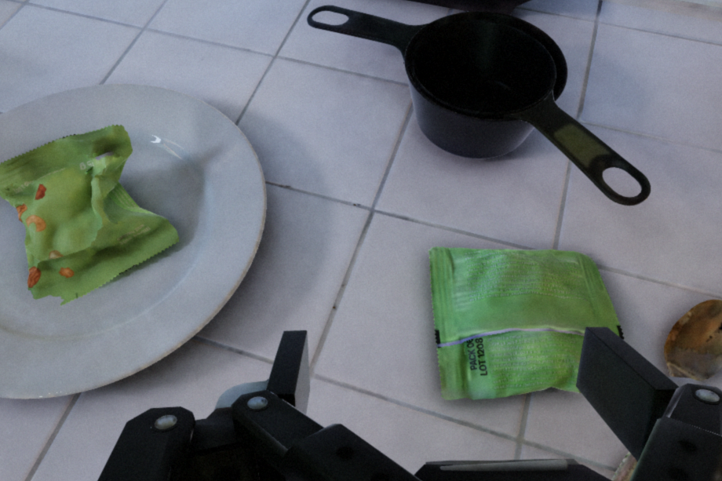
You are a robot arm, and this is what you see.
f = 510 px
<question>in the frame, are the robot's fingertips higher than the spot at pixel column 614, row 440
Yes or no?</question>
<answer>Yes.</answer>
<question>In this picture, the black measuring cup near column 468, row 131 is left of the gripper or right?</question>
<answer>From what I can see, right.</answer>
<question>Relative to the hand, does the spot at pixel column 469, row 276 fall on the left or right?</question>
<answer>It's right for the spot at pixel column 469, row 276.</answer>
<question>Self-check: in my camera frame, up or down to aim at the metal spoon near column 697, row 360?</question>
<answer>It has to go down to point at the metal spoon near column 697, row 360.</answer>
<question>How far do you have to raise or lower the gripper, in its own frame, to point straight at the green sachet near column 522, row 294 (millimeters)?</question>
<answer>The up/down offset of the green sachet near column 522, row 294 from the tool axis, in gripper coordinates, is 19 mm down.</answer>
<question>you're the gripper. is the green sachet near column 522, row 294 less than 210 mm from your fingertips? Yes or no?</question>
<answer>yes</answer>
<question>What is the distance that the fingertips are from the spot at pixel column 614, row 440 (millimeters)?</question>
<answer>Looks like 140 mm.</answer>
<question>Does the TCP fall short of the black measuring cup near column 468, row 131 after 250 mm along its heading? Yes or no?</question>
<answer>no</answer>
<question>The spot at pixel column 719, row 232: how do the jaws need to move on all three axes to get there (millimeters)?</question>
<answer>193 mm to the right, 0 mm up and 139 mm forward in the gripper frame.</answer>
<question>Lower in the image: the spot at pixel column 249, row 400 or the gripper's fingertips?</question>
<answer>In the image, the spot at pixel column 249, row 400 appears lower than the gripper's fingertips.</answer>
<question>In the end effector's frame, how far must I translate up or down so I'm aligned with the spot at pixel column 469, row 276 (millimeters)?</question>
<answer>The TCP, moving up or down in the tool frame to center on the spot at pixel column 469, row 276, needs to go 15 mm down.</answer>
